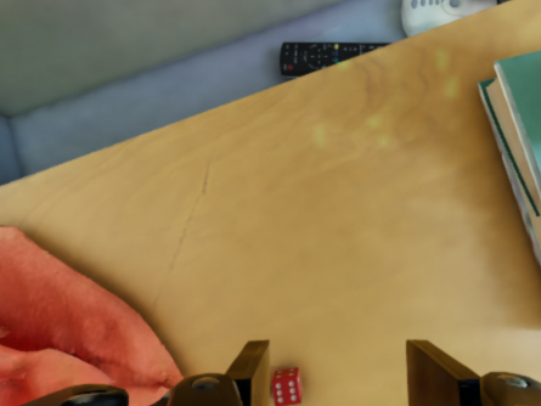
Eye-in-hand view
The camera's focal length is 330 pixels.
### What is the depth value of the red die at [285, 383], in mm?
180 mm

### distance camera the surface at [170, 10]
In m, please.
0.417 m

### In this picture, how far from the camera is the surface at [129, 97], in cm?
50.3 cm

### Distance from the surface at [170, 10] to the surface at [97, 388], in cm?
44.9 cm

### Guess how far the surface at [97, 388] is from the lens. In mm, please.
64 mm

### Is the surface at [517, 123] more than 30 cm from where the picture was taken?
No

